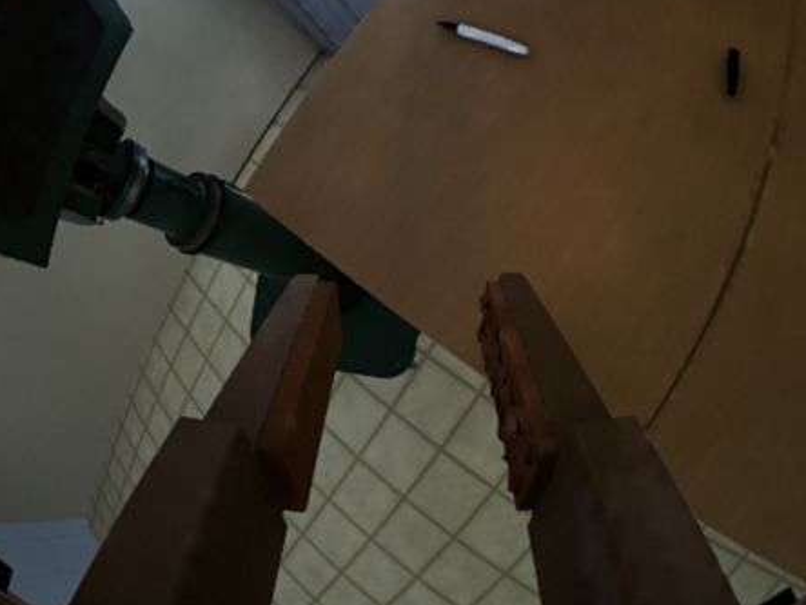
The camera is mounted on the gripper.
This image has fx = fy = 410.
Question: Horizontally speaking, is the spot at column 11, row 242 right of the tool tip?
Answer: no

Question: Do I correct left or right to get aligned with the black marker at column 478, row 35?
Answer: Easy: right.

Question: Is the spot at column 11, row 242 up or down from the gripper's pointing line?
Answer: To aim directly at the spot at column 11, row 242, the end effector must shift, in its own frame, down.

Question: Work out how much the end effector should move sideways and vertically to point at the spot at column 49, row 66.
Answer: 0.354 m to the left and 0.086 m up in the end effector's frame.

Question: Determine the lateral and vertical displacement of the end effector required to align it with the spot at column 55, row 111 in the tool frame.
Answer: 0.361 m to the left and 0.038 m up to line up with the spot at column 55, row 111.

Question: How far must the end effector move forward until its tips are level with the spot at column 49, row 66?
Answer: Roughly 0.256 m.

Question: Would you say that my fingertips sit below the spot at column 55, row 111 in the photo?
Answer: Yes.

